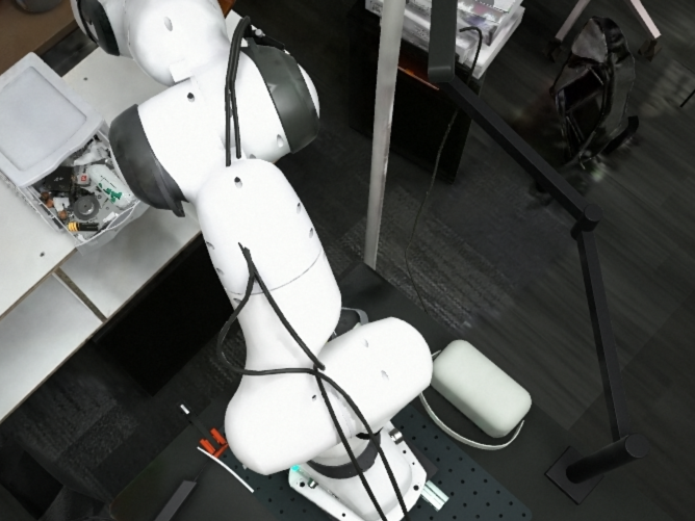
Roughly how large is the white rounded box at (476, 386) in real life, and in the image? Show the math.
Actual size: about 16.2 cm
Edges: (437, 352), (518, 422)
Size in the image = sqrt((518 - 437)^2 + (422 - 352)^2) = 107 px
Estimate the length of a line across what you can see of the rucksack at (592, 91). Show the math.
Actual size: about 38.5 cm
Edges: (588, 21), (597, 154)
Size in the image = sqrt((597 - 588)^2 + (154 - 21)^2) = 133 px
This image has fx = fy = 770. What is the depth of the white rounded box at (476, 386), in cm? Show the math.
Distance = focal length * actual size / size in the image = 770 * 16.2 / 107 = 116.6 cm
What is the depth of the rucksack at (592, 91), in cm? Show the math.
Distance = focal length * actual size / size in the image = 770 * 38.5 / 133 = 222.9 cm
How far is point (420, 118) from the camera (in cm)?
213.9
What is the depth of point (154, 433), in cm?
210.3
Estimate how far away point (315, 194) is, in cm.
234.1
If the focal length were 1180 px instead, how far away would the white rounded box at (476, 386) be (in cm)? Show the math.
Distance = focal length * actual size / size in the image = 1180 * 16.2 / 107 = 178.7 cm
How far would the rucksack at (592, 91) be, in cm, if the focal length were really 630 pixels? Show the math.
Distance = focal length * actual size / size in the image = 630 * 38.5 / 133 = 182.4 cm
